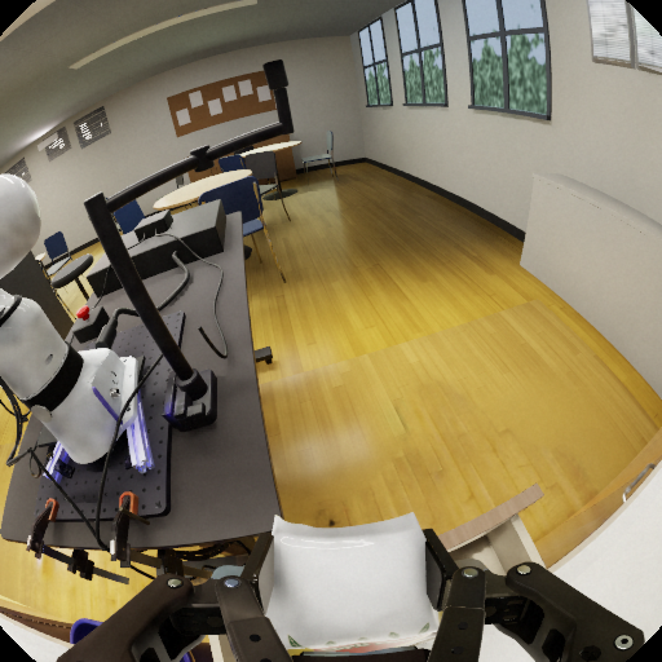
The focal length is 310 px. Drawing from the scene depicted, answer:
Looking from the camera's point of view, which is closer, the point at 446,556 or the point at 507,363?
the point at 446,556

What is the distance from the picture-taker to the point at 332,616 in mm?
84

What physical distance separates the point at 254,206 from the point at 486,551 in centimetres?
198.6

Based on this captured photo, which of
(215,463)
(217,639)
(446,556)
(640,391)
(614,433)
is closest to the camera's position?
(446,556)

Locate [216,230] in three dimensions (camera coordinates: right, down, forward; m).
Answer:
(-0.337, -0.295, 0.825)

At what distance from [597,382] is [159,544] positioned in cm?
184.0

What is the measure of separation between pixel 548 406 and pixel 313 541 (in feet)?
4.849

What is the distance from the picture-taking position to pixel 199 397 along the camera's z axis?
1.390 feet

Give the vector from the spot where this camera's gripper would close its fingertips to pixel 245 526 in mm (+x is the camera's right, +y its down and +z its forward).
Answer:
(-109, 130, 179)

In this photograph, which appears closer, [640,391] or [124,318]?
[124,318]

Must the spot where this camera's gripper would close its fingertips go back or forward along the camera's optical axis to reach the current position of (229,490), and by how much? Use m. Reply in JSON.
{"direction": "forward", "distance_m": 0.216}

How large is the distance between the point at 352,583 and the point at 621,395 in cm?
180.6

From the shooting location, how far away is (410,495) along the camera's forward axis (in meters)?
0.995

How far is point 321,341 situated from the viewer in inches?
66.51

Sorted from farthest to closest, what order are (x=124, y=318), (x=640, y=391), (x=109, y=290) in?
(x=640, y=391) > (x=109, y=290) > (x=124, y=318)

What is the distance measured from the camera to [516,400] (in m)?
1.209

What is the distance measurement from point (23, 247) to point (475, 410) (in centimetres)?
146.9

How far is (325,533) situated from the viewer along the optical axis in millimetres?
103

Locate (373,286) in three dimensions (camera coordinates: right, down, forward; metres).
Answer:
(0.283, -0.300, 2.027)

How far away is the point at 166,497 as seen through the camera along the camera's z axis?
1.041 ft

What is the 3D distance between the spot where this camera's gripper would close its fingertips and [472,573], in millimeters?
66

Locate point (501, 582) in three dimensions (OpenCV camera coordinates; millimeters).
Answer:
(58, 86, 67)

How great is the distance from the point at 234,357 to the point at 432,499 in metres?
0.910

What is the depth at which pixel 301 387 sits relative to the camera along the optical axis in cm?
146.7

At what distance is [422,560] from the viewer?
0.095m

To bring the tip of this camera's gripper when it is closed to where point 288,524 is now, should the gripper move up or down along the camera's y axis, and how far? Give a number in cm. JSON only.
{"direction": "up", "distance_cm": 2.0}
